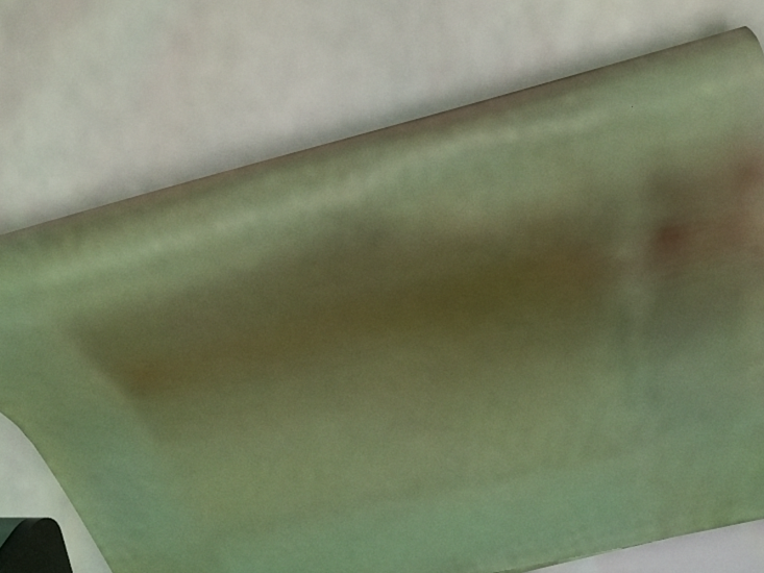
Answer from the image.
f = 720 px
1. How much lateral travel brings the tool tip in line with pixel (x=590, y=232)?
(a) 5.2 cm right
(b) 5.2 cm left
(a) 5.2 cm right
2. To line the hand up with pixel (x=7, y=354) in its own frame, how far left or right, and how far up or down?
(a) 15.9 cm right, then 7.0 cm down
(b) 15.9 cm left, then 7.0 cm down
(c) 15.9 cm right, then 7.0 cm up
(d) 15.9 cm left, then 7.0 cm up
(b) 15.9 cm left, then 7.0 cm down
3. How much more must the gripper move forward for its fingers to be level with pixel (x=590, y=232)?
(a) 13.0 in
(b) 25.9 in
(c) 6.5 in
(c) 6.5 in
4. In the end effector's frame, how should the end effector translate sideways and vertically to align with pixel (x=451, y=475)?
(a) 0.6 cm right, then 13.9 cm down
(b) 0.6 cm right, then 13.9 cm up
(a) 0.6 cm right, then 13.9 cm down
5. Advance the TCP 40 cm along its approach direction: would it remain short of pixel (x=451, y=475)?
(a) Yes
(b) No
(b) No
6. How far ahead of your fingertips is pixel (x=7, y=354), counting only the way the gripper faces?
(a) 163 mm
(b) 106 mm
(a) 163 mm
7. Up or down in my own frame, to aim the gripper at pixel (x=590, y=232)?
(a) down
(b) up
(a) down
